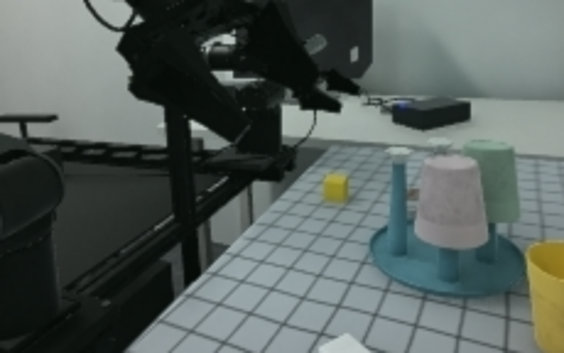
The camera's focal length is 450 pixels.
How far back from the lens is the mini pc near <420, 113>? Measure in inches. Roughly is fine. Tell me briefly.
Approximately 46 inches.

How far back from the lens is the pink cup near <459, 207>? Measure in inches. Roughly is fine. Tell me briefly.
Approximately 19 inches.

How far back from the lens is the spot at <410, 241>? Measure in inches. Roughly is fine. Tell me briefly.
Approximately 24 inches.

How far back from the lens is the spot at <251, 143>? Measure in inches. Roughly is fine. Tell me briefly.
Approximately 38 inches.

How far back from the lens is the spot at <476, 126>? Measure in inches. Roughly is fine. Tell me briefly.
Approximately 48 inches.

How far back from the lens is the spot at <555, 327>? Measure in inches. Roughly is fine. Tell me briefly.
Approximately 16 inches.

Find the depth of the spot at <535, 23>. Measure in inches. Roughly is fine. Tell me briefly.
Estimated at 54 inches.

